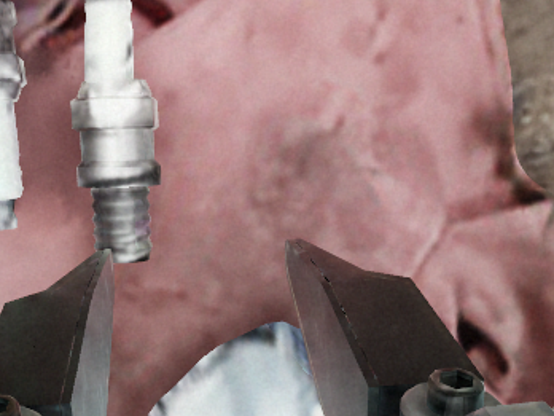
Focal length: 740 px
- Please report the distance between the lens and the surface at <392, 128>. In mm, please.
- 204 mm
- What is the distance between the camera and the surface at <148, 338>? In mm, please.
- 193 mm
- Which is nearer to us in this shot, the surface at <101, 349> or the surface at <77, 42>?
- the surface at <101, 349>
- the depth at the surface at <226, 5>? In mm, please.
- 192 mm
